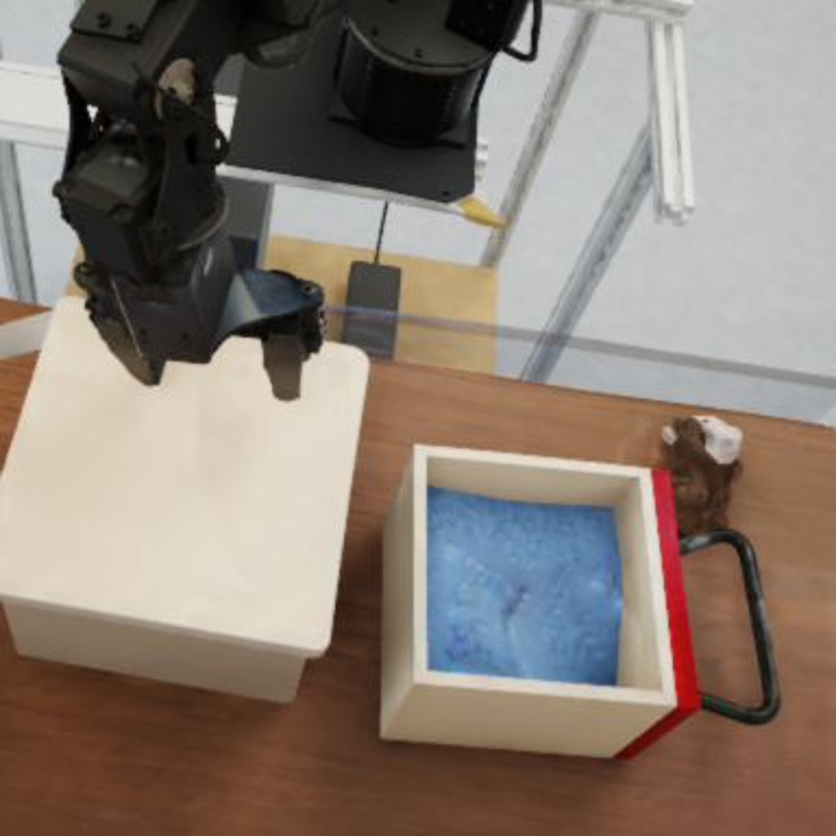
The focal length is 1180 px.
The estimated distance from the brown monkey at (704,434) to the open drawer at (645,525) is 11 centimeters.
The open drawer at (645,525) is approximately 19 centimeters in width.
